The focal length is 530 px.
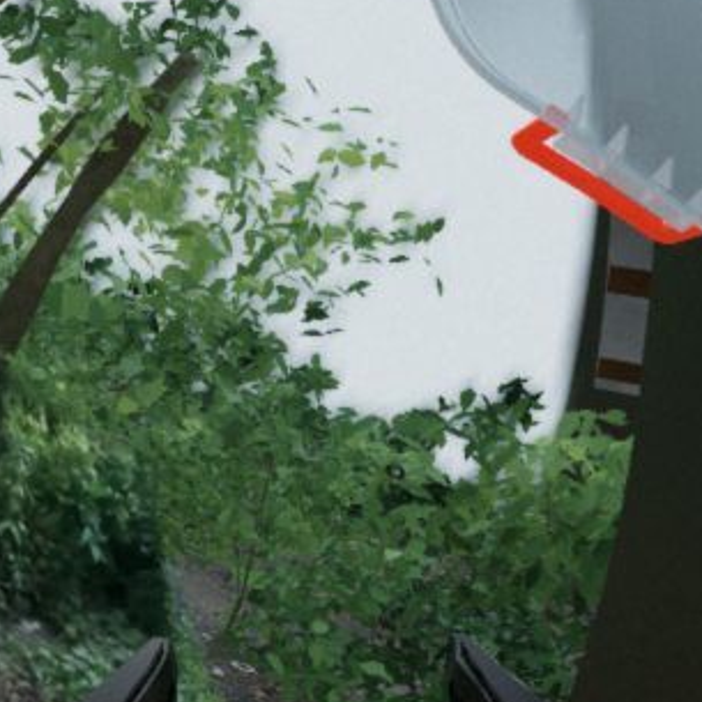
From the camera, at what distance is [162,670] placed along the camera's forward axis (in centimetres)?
9.4

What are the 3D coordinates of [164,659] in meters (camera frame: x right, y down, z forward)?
(-0.039, 0.069, 0.099)

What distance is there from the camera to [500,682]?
3.54 inches

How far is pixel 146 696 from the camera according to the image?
8.3cm

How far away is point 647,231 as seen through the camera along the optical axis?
214mm

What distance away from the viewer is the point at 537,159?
20.6 cm

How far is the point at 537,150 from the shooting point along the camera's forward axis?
202 mm

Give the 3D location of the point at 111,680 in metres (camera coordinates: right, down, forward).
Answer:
(-0.046, 0.068, 0.085)

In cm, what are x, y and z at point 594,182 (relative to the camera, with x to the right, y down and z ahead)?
(10.7, -7.0, 20.6)

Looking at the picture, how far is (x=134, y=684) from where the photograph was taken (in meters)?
0.086

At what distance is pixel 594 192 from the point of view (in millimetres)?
208

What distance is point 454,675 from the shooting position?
0.104 metres

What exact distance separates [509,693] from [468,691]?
0.011m
